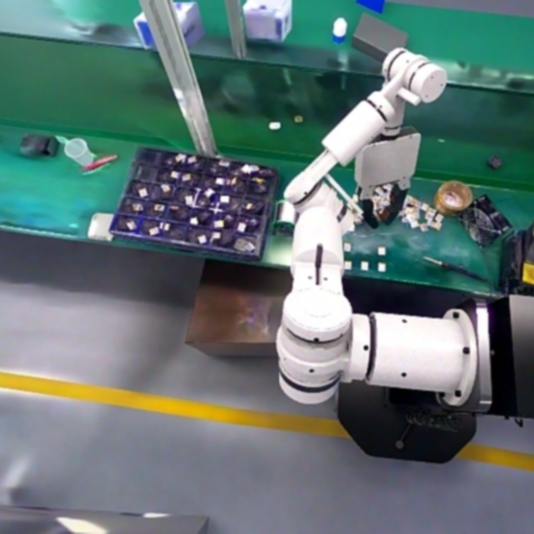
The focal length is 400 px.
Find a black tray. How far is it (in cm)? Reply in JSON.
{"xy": [146, 157], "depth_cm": 124.8}
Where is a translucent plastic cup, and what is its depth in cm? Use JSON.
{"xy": [71, 148], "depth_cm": 124.8}
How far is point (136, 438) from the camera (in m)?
1.715
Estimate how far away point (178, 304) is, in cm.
189.9
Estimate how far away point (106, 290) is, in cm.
191.8
